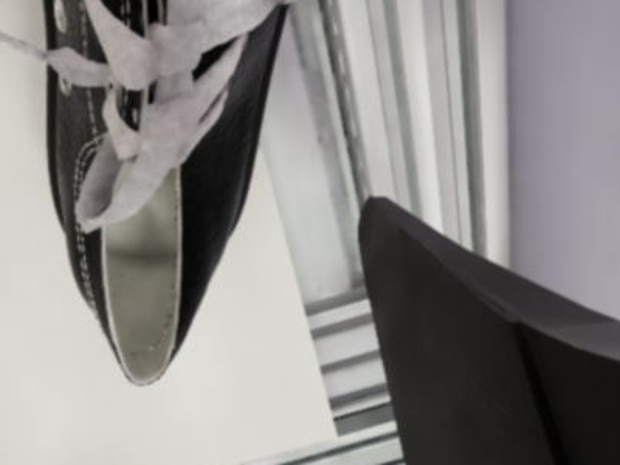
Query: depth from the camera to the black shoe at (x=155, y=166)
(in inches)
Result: Roughly 5.4 inches from the viewpoint.
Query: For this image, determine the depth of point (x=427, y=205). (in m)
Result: That's 0.301 metres.
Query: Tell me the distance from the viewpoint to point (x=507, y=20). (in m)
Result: Somewhere near 0.295 metres.
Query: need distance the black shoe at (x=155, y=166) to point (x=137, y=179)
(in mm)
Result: I'd say 5 millimetres.
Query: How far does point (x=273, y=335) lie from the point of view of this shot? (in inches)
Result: The depth is 12.4 inches.
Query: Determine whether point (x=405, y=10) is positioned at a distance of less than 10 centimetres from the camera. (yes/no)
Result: No.
